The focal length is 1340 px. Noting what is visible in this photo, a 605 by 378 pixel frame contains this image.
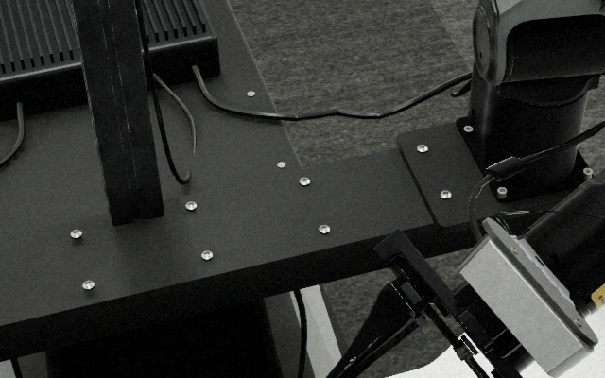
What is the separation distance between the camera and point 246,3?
2.52 meters

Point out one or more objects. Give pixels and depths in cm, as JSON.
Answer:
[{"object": "wire", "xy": [21, 110], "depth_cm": 112.1}]

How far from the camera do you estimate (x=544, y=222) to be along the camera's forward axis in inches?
27.87

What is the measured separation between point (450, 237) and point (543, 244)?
32.8cm

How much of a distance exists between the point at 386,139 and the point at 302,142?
0.14 m

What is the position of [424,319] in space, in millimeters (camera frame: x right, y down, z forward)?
(67, 72, 737)

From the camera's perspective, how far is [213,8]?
4.101ft

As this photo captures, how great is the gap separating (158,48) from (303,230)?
235 millimetres

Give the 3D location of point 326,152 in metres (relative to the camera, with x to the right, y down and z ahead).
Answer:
(0.040, -0.060, 2.213)

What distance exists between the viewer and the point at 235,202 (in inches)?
40.35

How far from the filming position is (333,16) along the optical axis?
2.48 meters

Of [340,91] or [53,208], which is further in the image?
[340,91]

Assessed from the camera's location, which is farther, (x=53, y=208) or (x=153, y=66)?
(x=153, y=66)

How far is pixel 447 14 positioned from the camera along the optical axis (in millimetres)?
2476

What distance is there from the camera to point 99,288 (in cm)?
96.7

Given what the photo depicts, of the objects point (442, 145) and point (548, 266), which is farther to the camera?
point (442, 145)

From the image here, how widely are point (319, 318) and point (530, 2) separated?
1.700 ft

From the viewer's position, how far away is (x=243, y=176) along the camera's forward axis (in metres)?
1.08
